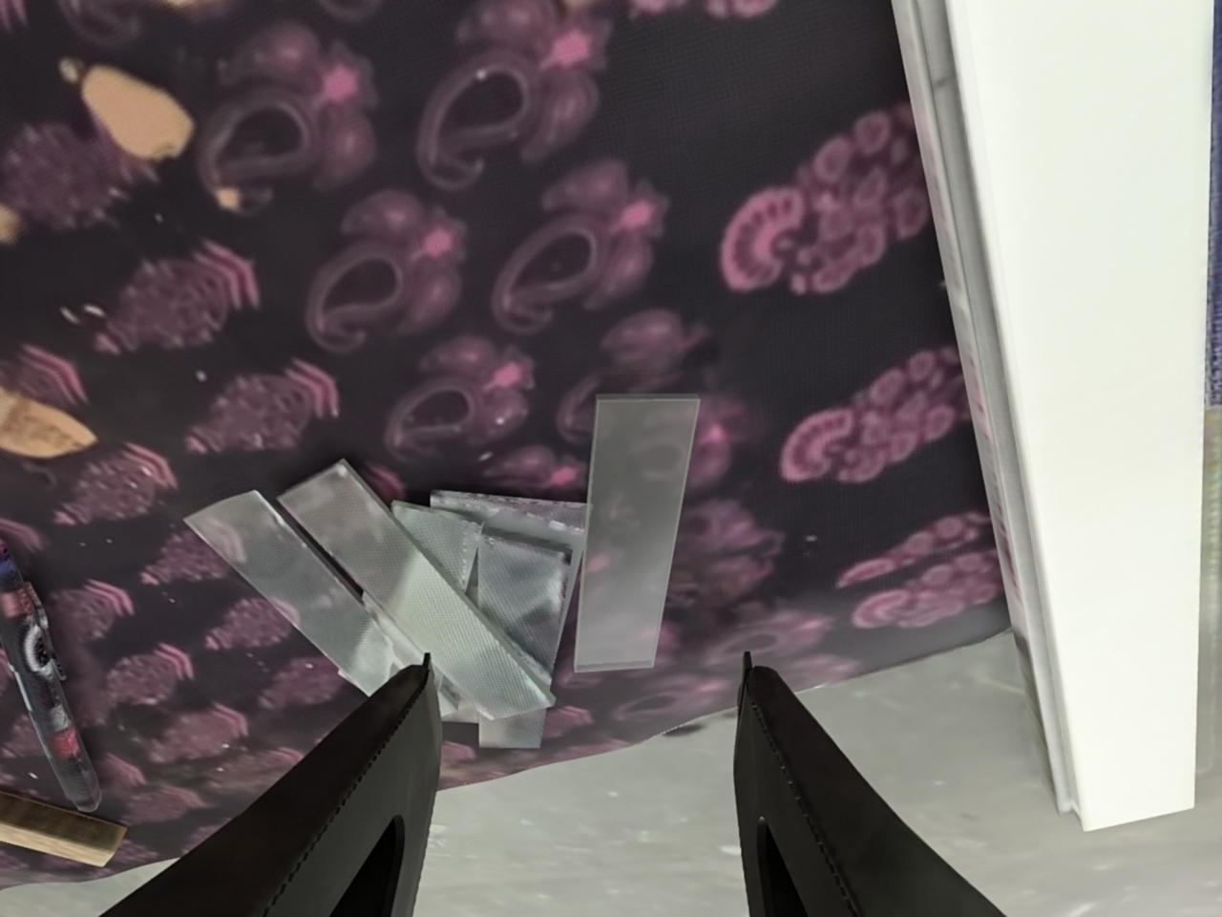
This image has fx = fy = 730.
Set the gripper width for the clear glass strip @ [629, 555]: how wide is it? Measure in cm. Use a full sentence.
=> A gripper closing on the clear glass strip @ [629, 555] needs an opening of about 2.7 cm.
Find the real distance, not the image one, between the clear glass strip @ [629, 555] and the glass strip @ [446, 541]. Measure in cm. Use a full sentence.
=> The distance of the clear glass strip @ [629, 555] from the glass strip @ [446, 541] is about 5.3 cm.
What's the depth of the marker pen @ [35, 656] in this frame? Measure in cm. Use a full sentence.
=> The distance between the lens and the marker pen @ [35, 656] is 23.9 cm.
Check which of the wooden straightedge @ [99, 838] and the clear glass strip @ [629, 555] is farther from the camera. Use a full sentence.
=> Seen from the camera, of the wooden straightedge @ [99, 838] and the clear glass strip @ [629, 555] the further one is the wooden straightedge.
